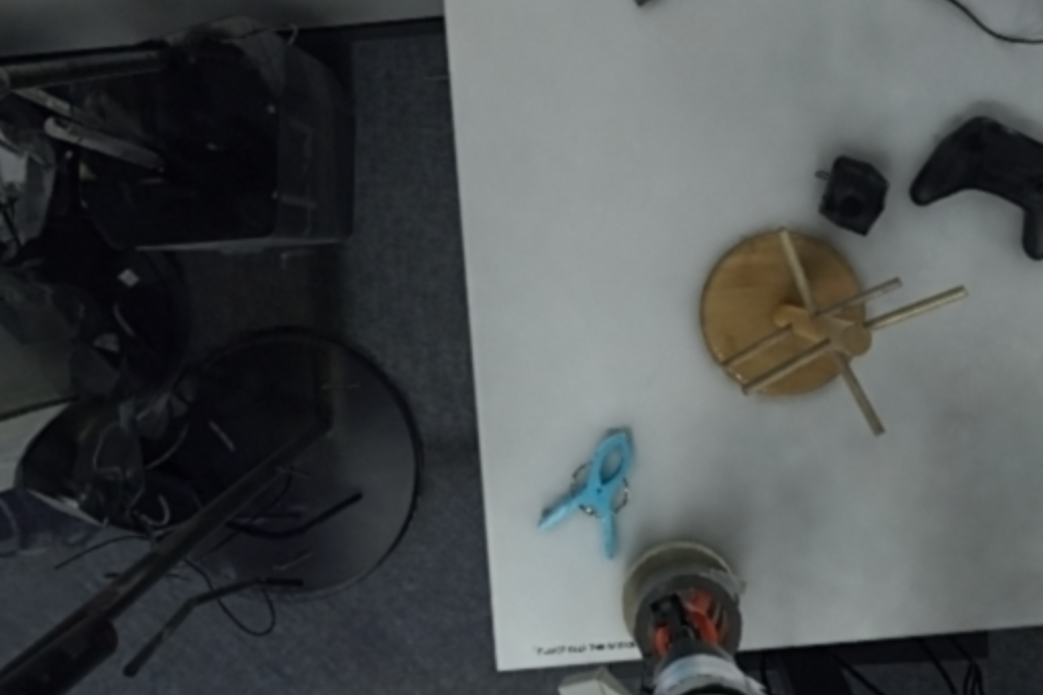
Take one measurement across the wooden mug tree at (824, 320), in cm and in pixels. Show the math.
Actual size ≈ 14.0 cm
Opposite edges: (800, 395), (845, 260)
Size in pixels = √((845 - 800)² + (395 - 260)²) = 142 px
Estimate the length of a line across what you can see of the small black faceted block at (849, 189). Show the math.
Actual size ≈ 6.5 cm
Opposite edges: (838, 226), (859, 161)
Size in pixels = √((859 - 838)² + (226 - 161)²) = 68 px
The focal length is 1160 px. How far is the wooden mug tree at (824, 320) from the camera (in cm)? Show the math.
Distance = focal length × actual size / size in pixels = 1160 × 14.0 / 142 = 114.4 cm
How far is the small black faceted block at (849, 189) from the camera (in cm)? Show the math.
Distance = focal length × actual size / size in pixels = 1160 × 6.5 / 68 = 110.9 cm
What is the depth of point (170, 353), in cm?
179.6
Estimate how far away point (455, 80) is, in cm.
115.1
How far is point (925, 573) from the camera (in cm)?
117.3
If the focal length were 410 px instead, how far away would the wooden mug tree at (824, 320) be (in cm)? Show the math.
Distance = focal length × actual size / size in pixels = 410 × 14.0 / 142 = 40.4 cm
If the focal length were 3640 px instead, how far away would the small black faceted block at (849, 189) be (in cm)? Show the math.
Distance = focal length × actual size / size in pixels = 3640 × 6.5 / 68 = 347.9 cm
